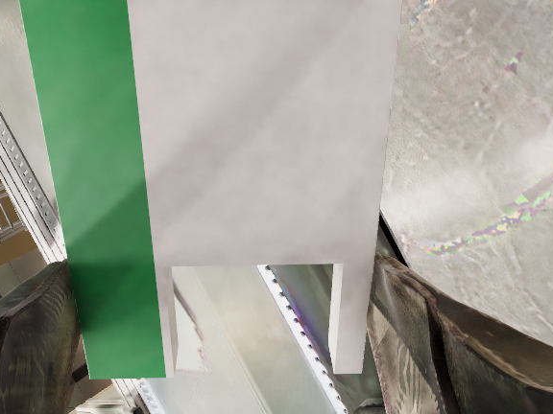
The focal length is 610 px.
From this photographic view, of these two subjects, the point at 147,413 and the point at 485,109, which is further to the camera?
the point at 147,413

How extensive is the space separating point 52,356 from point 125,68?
0.06m

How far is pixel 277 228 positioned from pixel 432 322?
0.136 ft

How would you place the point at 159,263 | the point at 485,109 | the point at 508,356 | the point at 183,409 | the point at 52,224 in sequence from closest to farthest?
the point at 508,356 < the point at 159,263 < the point at 485,109 < the point at 183,409 < the point at 52,224

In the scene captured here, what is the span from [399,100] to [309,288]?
6.34 inches

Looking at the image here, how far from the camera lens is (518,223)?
0.943 ft

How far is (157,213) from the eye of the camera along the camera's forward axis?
12.9 centimetres

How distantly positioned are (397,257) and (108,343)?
0.23m

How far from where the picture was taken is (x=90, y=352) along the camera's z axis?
0.15 meters

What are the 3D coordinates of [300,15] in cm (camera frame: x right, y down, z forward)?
(0.4, -3.4, 11.0)

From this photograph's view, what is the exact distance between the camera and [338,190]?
12.9 centimetres

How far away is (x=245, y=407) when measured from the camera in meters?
0.57

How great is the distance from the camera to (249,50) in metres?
0.11

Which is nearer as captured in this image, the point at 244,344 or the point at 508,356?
the point at 508,356

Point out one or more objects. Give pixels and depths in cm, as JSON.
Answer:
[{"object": "green white slab", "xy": [240, 142], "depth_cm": 12.2}]

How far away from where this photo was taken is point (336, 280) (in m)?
0.15

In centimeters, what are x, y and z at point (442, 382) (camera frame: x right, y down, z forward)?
(2.6, 2.8, 9.8)

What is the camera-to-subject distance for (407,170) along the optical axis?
320 millimetres
